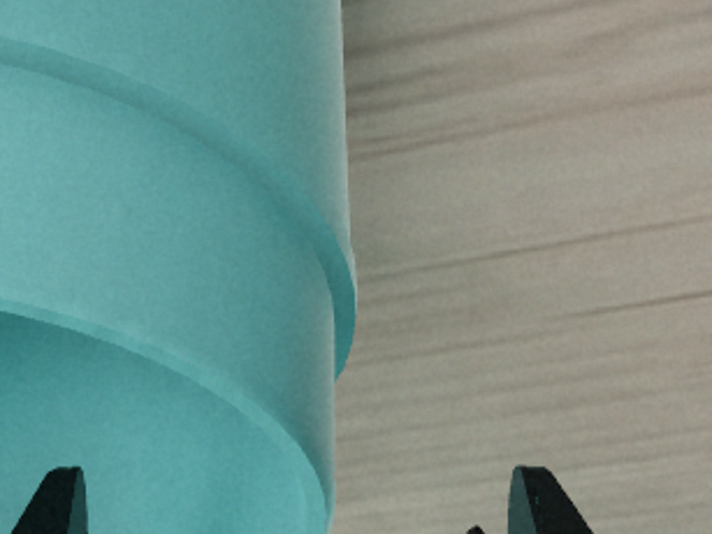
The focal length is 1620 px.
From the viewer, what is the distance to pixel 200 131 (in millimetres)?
81

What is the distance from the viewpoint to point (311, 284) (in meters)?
0.088

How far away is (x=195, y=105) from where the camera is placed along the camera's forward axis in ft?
0.263

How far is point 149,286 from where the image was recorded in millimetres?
74

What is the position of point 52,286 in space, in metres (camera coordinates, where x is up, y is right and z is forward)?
(-0.001, -0.013, 0.071)

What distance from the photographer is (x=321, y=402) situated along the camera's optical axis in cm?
8.6

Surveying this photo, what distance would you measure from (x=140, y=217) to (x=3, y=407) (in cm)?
4.7

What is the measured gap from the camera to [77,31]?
7.7 cm

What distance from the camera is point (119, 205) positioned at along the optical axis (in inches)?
2.97

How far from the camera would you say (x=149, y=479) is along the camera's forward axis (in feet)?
0.364

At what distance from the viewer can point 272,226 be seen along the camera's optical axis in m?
0.084

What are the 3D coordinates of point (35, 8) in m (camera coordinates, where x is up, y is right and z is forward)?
(0.012, -0.015, 0.077)

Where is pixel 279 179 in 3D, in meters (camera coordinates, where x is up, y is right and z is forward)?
(0.005, -0.004, 0.085)

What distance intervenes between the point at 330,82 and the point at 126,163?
0.074 feet

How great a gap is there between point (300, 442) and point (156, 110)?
0.71 inches

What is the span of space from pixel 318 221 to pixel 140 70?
0.014m

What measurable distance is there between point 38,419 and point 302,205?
0.040 meters
